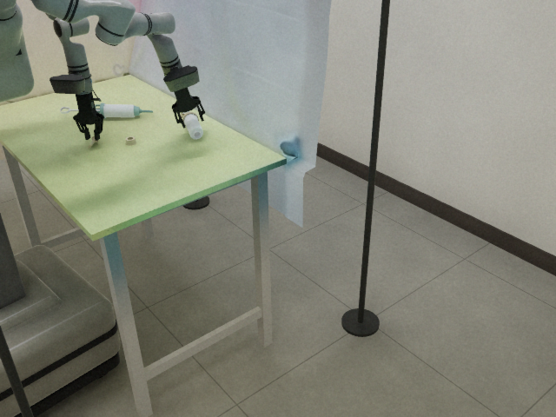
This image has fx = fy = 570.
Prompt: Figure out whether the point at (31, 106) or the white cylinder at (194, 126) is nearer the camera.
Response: The white cylinder at (194, 126)

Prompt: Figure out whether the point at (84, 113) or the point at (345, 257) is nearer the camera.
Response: The point at (84, 113)

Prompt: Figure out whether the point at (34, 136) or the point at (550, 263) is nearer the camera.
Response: The point at (34, 136)

